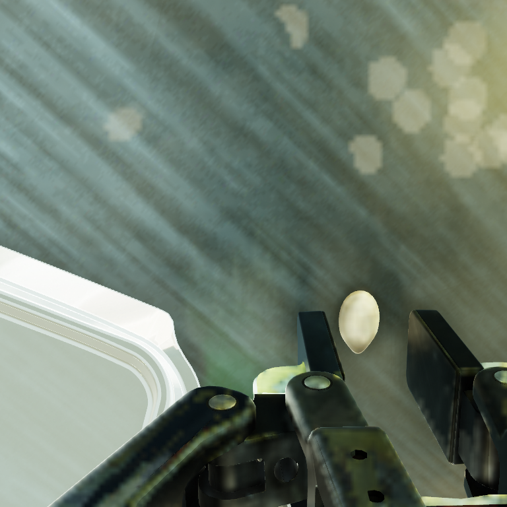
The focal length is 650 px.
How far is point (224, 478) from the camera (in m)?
0.12
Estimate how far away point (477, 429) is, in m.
0.13
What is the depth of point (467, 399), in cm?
13.1
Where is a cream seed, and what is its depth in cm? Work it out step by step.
Position in the image: (358, 313)
Edges: (338, 322), (378, 322)
Size in the image = 378 - 338 = 40 px
Physical size: about 1.1 cm
Distance from the camera = focal length * physical size / size in the image = 650 * 1.1 / 40 = 17.9 cm
